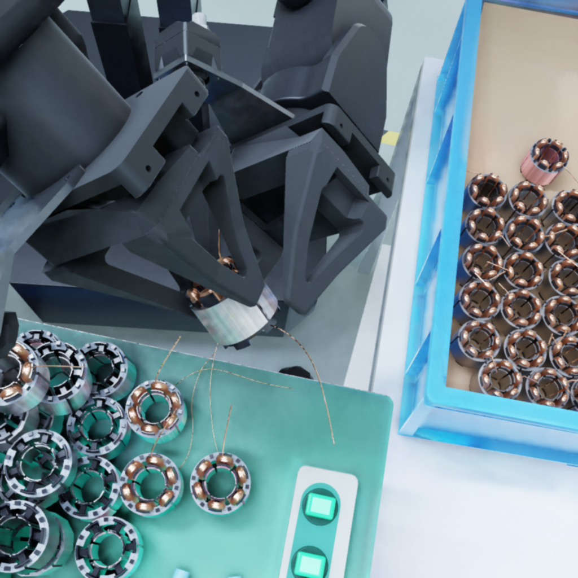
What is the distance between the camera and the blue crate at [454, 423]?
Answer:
around 63.6 cm
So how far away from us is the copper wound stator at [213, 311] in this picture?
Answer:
around 31.7 cm
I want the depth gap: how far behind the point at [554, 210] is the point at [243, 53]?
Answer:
around 73.9 cm
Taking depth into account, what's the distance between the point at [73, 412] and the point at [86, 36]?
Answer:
around 113.7 cm
